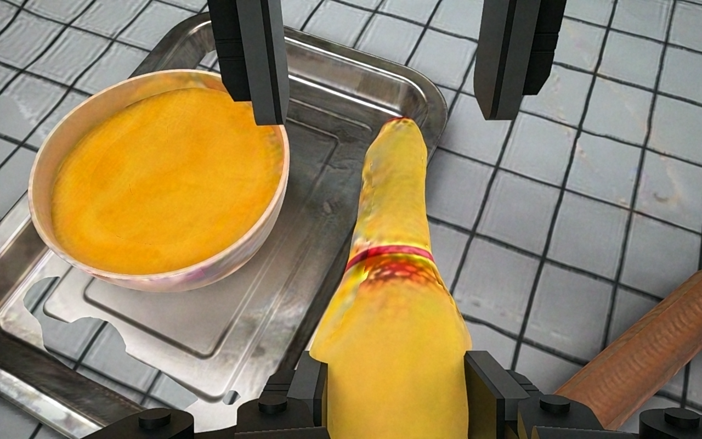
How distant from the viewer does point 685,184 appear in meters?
0.319

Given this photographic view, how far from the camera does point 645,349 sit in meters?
0.246

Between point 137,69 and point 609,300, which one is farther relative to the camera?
point 137,69

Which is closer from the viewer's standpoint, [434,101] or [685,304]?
[685,304]

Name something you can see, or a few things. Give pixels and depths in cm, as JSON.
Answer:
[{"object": "yellow rubber chicken", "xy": [414, 375], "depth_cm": 12.0}]

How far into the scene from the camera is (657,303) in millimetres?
283

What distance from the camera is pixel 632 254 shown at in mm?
296

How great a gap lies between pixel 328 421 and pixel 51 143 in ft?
0.699

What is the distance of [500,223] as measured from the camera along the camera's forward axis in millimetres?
306

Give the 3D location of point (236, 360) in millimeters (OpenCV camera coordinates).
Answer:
(-54, 67, 268)

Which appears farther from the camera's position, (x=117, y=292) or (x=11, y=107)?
(x=11, y=107)

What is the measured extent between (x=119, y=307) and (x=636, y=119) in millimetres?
314

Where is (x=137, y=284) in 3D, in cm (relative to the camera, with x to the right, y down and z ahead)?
(-8.8, 2.7, 23.3)

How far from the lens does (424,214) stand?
0.153 metres

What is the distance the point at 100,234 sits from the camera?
250 millimetres

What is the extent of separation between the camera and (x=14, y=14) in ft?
1.275

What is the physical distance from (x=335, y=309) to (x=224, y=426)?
147mm

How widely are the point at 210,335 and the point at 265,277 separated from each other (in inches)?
1.55
